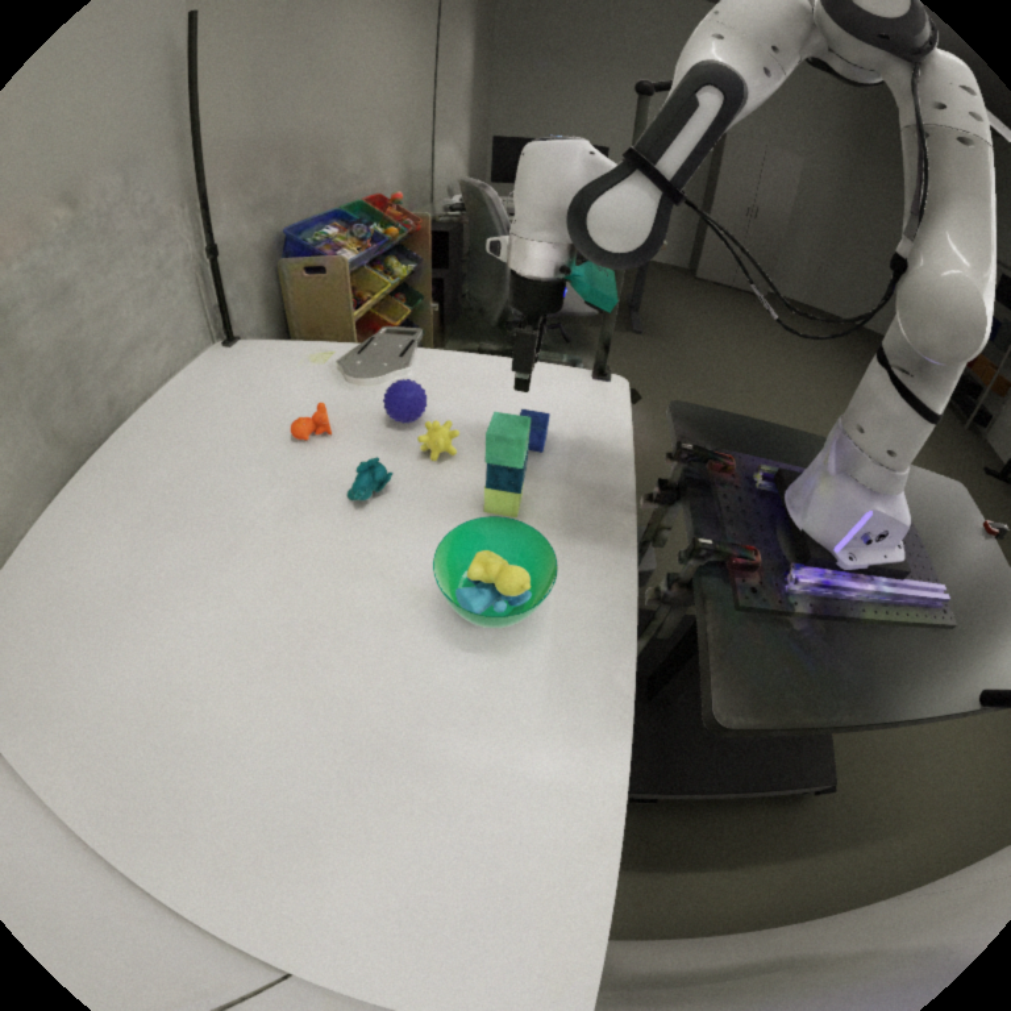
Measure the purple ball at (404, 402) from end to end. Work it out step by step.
Actual size ~ 8.2 cm
Endpoints: (404, 379), (404, 422)
Apparent size = 422 - 379 = 43 px
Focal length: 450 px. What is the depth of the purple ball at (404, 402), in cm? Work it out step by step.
Depth = focal length * actual size / apparent size = 450 * 8.2 / 43 = 85.8 cm
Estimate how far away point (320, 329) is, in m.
1.457
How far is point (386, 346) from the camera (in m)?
1.041
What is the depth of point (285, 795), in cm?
39.2
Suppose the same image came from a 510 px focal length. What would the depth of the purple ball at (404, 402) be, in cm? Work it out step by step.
Depth = focal length * actual size / apparent size = 510 * 8.2 / 43 = 97.3 cm
